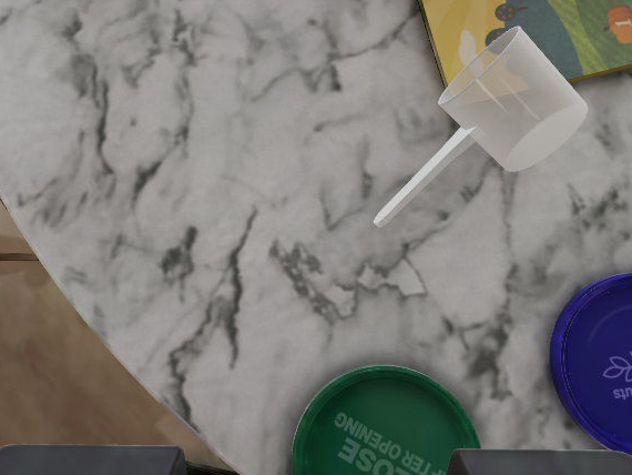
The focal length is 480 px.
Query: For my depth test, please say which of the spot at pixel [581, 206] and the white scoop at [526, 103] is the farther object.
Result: The spot at pixel [581, 206] is more distant.
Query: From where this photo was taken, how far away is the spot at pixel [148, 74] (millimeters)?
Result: Somewhere near 259 mm.
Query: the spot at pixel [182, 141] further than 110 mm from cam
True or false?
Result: true
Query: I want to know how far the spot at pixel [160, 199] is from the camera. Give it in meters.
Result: I'd say 0.247 m.
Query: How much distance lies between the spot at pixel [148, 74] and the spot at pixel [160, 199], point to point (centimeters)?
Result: About 7.0 cm apart.
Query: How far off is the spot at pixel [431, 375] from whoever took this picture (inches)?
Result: Approximately 9.2 in.
